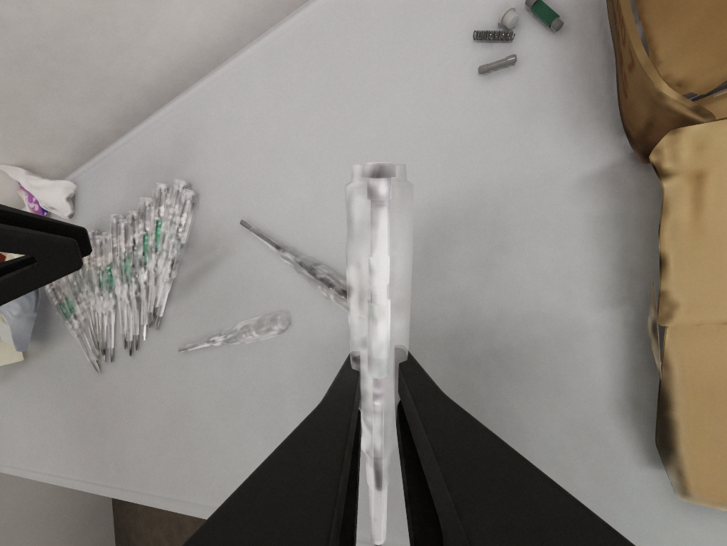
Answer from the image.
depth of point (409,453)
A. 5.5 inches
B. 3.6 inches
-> B. 3.6 inches
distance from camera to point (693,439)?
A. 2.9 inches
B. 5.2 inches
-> B. 5.2 inches
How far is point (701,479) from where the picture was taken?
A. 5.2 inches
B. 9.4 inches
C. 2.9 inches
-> A. 5.2 inches
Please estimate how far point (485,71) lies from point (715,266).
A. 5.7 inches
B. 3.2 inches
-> A. 5.7 inches
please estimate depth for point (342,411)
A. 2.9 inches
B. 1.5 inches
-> A. 2.9 inches
